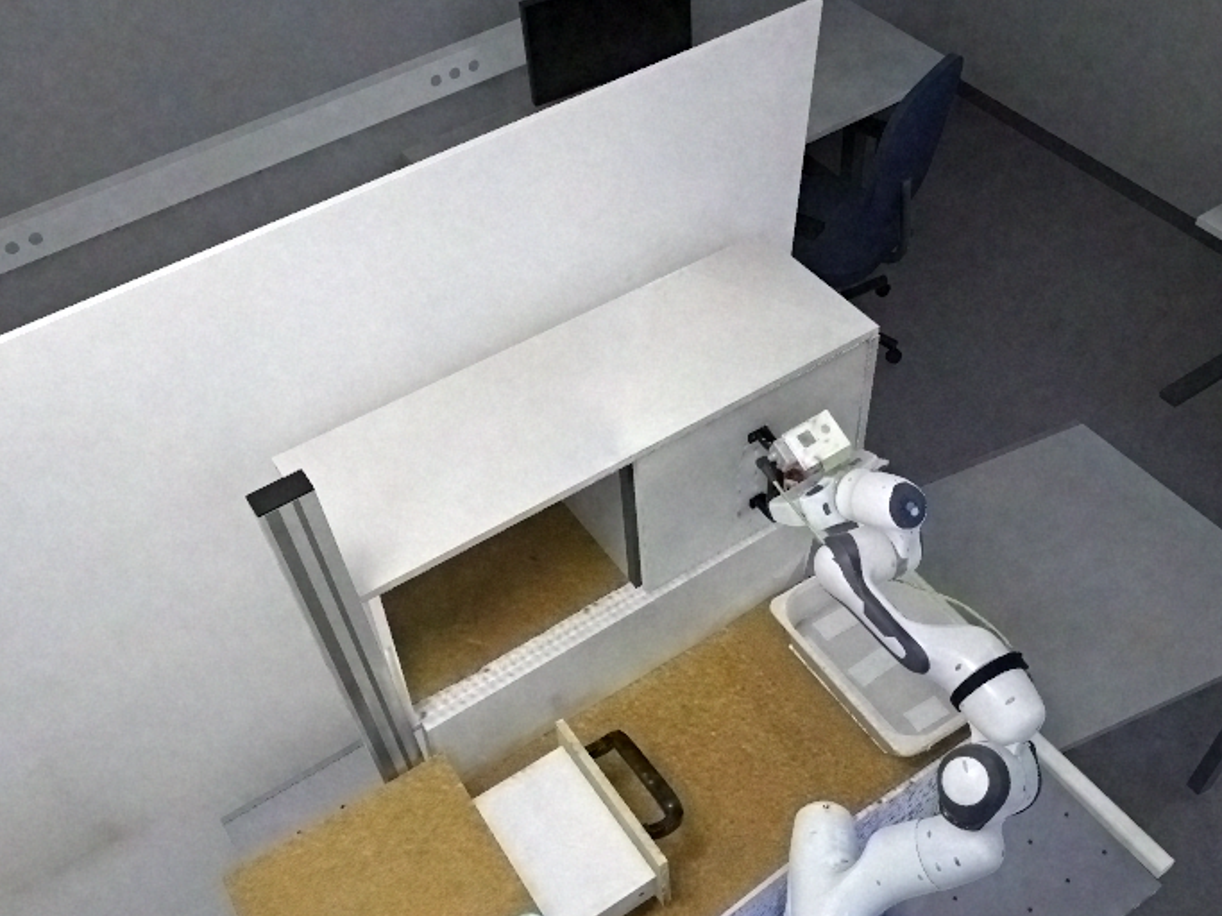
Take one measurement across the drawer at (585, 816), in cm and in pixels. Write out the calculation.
True size ~ 31.2 cm
Edges: (547, 755), (640, 904)
Size in the image = sqrt((640 - 547)**2 + (904 - 755)**2) = 176 px
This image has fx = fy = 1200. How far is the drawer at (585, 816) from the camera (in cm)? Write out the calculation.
Depth = focal length * true size / size in the image = 1200 * 31.2 / 176 = 212.7 cm
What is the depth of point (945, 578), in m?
2.727
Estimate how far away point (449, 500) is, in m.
1.873
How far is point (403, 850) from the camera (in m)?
1.949
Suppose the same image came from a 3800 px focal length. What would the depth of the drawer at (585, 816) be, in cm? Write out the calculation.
Depth = focal length * true size / size in the image = 3800 * 31.2 / 176 = 673.6 cm
